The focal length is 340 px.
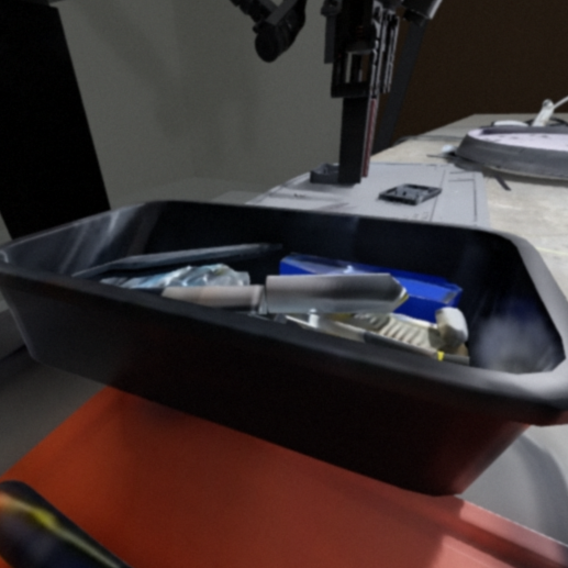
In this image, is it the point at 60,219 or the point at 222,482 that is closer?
the point at 222,482

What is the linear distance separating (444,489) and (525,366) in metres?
0.038

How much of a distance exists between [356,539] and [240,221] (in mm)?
153

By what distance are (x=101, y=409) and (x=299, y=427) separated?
0.253 ft

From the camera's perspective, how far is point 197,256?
166 millimetres

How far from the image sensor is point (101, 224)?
17.1cm

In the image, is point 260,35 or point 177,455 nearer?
point 177,455

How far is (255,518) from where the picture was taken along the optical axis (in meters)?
0.088

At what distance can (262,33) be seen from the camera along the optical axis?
0.838 m

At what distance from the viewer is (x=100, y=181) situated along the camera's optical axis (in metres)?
0.679

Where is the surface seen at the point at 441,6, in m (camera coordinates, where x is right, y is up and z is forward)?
(0.616, 1.126, 1.616)

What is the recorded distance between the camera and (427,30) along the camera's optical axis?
166.5cm

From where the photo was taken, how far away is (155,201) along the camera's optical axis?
0.665ft

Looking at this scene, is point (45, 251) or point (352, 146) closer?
point (45, 251)

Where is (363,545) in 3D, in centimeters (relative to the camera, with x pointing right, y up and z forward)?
(2.0, -6.7, 8.4)

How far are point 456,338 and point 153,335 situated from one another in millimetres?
97

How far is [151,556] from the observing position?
77mm
